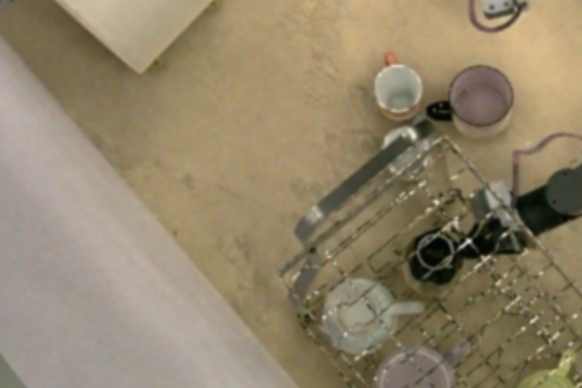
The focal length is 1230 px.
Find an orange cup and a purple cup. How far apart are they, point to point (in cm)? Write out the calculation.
Orange cup: at (401, 95), depth ≈ 181.0 cm
Purple cup: at (485, 105), depth ≈ 179.9 cm
Offset across the image ≈ 12.3 cm
Depth offset = 181.0 - 179.9 = 1.1 cm
Distance = sqrt(offset across the image^2 + depth offset^2) = sqrt(12.3^2 + 1.1^2) = 12.3 cm
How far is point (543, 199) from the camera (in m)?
1.541
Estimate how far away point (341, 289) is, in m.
1.615
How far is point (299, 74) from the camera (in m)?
1.833
